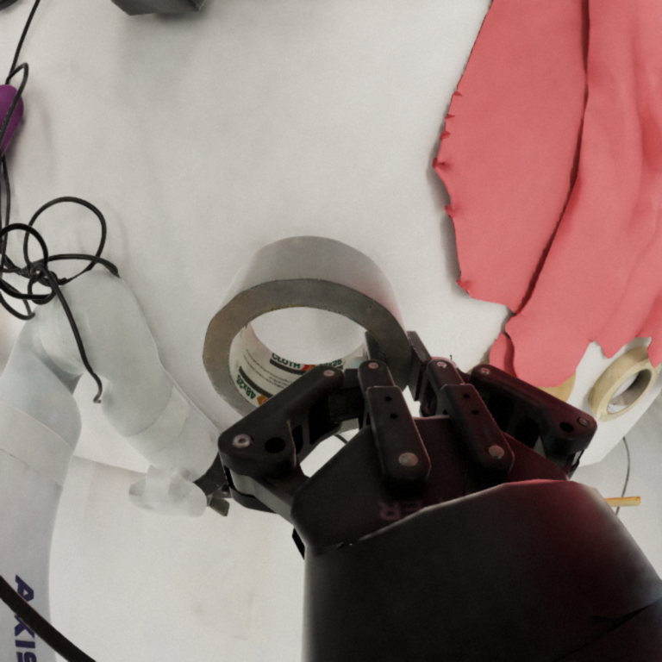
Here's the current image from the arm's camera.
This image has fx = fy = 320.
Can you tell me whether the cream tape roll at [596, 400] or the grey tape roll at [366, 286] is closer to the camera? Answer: grey tape roll
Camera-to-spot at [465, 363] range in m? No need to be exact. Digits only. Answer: 0.27
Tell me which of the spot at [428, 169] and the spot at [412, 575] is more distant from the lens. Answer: spot at [428, 169]
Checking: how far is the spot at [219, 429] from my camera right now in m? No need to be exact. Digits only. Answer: 0.33
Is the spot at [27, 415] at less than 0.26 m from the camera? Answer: yes
